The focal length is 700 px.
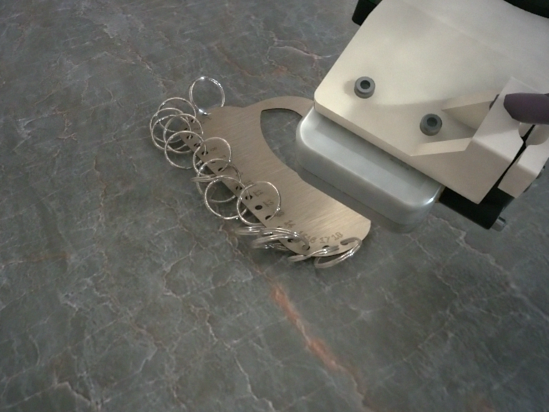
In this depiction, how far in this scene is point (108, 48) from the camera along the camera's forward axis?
0.510m

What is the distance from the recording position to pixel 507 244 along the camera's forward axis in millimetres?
304

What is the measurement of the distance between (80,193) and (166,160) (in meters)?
0.050

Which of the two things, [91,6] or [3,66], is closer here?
[3,66]

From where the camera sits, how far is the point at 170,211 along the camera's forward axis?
356mm

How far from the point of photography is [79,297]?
319 millimetres

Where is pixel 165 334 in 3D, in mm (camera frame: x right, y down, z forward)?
(-46, 54, 294)

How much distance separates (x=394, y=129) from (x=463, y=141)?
23 millimetres

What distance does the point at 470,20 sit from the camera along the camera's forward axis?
196 millimetres

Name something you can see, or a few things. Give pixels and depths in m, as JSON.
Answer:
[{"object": "metal keyring holder", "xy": [224, 141], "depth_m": 0.373}]

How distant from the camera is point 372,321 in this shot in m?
0.283

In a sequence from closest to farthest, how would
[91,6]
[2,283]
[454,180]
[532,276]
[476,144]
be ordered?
[476,144]
[454,180]
[532,276]
[2,283]
[91,6]

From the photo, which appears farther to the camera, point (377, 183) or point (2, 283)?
point (2, 283)

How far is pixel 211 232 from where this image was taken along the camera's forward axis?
1.113 feet

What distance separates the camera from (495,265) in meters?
0.296

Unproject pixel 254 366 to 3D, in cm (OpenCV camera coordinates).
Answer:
(-0.8, 6.3, 27.5)

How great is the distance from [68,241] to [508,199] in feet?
0.778

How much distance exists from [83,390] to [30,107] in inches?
9.57
